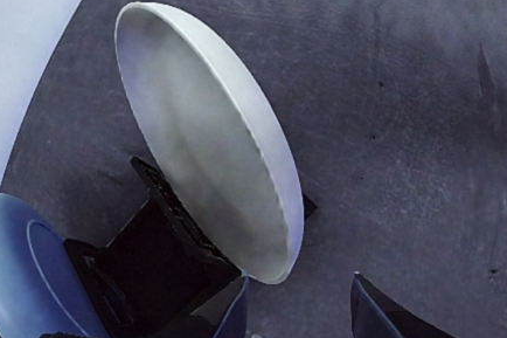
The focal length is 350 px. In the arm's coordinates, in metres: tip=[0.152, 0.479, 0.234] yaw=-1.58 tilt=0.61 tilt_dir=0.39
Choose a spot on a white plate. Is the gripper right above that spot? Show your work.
White plate: at (255, 205)
Going straight down, the gripper lands at: (341, 282)
Gap right in the image ≈ -0.051 m
Gap up in the image ≈ 0.051 m
Image right, in the arm's axes = (cos(yaw), sin(yaw)) = (cos(-1.58), sin(-1.58)) = (-0.009, -1.000)
Image up, in the arm's axes = (-sin(yaw), cos(yaw)) = (1.000, -0.009)
Move = gap right · image right + gap up · image up = -0.051 · (-0.009, -1.000) + 0.051 · (1.000, -0.009) = (0.051, 0.051) m
Goal = tip + move = (0.152, 0.479) + (0.051, 0.051) = (0.203, 0.530) m
Length of the move = √(0.051² + 0.051²) = 0.072 m
Lined up (within 0.02 m)? 0.072 ≥ 0.02, so no
